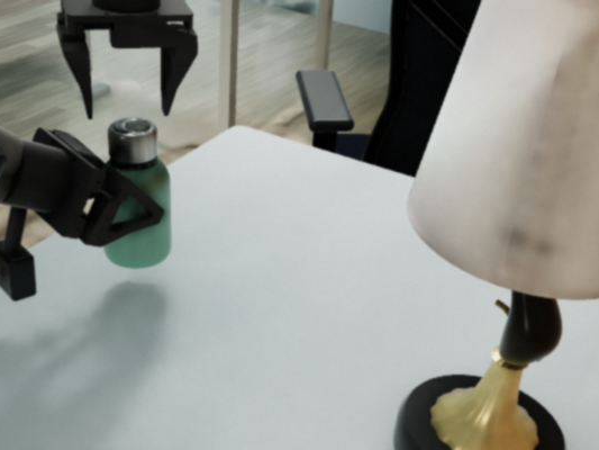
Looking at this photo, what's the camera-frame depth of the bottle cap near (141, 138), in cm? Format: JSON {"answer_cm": 76.5}
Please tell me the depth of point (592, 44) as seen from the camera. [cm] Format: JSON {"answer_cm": 45.2}
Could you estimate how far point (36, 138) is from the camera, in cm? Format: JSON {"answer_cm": 77.1}
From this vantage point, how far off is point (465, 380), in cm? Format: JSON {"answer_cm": 71.7}
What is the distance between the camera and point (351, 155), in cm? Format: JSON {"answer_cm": 185.7}
